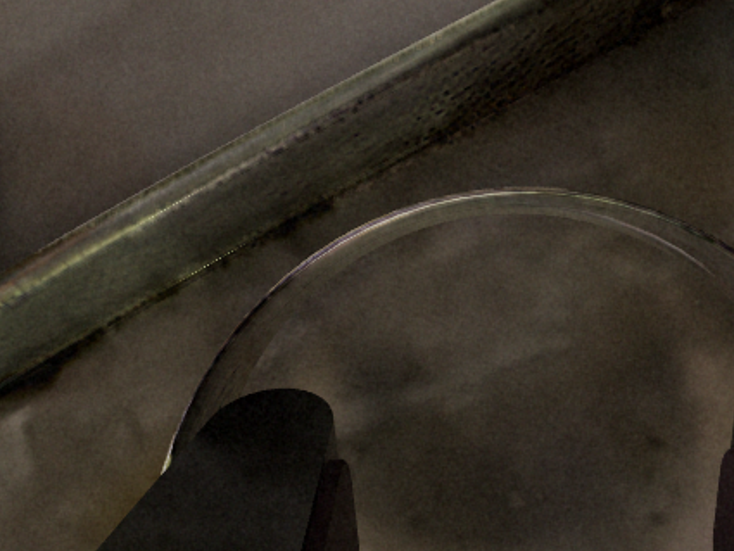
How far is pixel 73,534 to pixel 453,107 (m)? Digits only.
0.132
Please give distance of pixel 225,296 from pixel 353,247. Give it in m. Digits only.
0.062
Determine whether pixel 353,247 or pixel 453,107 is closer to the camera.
pixel 353,247
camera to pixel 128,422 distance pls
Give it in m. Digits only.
0.198
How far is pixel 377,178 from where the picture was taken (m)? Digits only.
0.191
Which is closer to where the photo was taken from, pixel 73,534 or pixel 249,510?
pixel 249,510
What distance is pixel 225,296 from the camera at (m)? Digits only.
0.196
